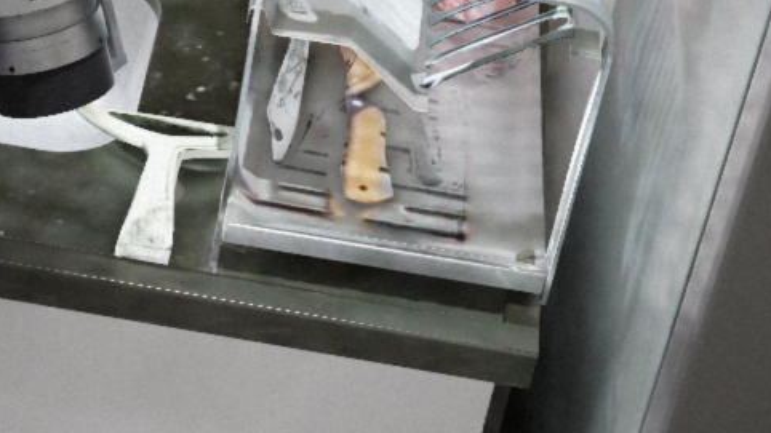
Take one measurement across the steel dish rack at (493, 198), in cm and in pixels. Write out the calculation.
Physical span ≈ 26.5 cm
Edge pixels: (249, 4), (612, 57)
Apparent span = sqrt((612 - 249)^2 + (57 - 4)^2) = 367 px
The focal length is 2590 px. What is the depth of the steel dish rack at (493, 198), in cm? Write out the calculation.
Depth = focal length * physical span / apparent span = 2590 * 26.5 / 367 = 187.0 cm
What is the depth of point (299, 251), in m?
1.96
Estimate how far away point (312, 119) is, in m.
2.08
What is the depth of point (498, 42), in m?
2.23
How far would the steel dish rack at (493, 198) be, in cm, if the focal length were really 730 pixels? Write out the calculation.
Depth = focal length * physical span / apparent span = 730 * 26.5 / 367 = 52.7 cm
